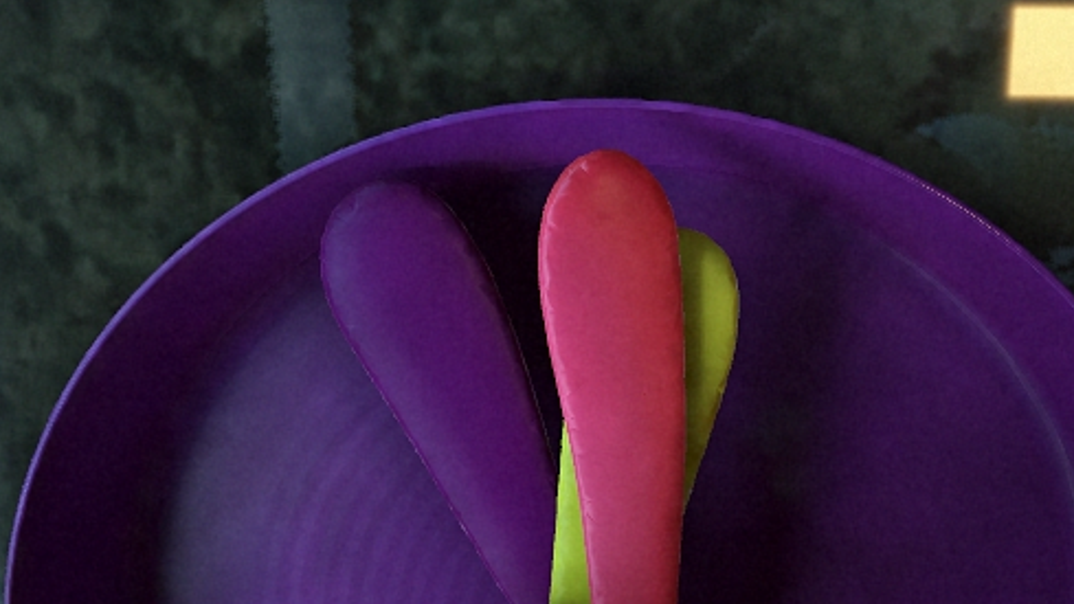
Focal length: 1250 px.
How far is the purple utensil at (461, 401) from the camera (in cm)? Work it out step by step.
Real size ≈ 2.1 cm
Endpoints: (406, 435), (524, 364)
Apparent size = √((524 - 406)² + (435 - 364)²) = 138 px
Distance from the camera = focal length · real size / apparent size = 1250 · 2.1 / 138 = 19.0 cm
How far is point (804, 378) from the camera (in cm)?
19.9
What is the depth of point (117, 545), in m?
0.202
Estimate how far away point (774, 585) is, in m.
0.210
